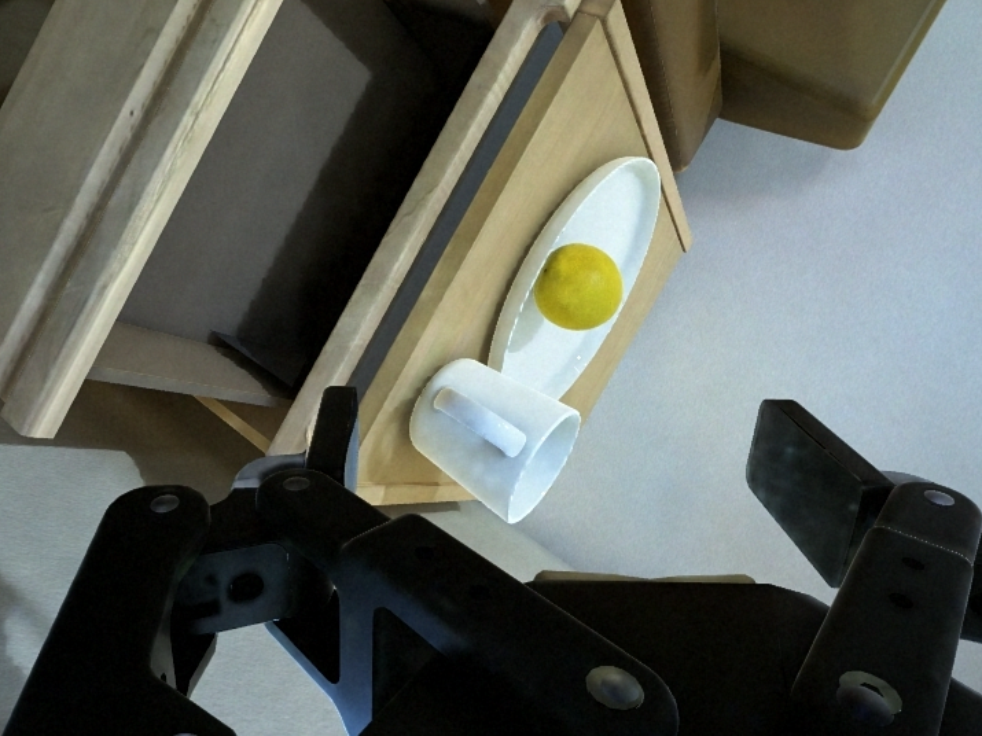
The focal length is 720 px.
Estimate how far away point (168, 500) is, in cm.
10.4
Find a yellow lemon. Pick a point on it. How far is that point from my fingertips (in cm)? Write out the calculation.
Where the fingertips would meet: pixel (546, 403), depth ≈ 17.1 cm
Yellow lemon: pixel (589, 291), depth ≈ 53.1 cm
Ahead = object depth - fingertip depth = 53.1 - 17.1 = 36.0 cm
Right of the fingertips ≈ 9.6 cm
Down from the fingertips ≈ -5.1 cm
Total distance = sqrt(ahead^2 + right^2 + down^2) = sqrt(36.0^2 + 9.6^2 + (-5.1)^2) = 37.6 cm
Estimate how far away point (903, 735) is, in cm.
6.6
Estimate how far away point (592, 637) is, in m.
0.076
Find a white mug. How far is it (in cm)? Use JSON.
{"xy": [510, 442], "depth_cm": 44.2}
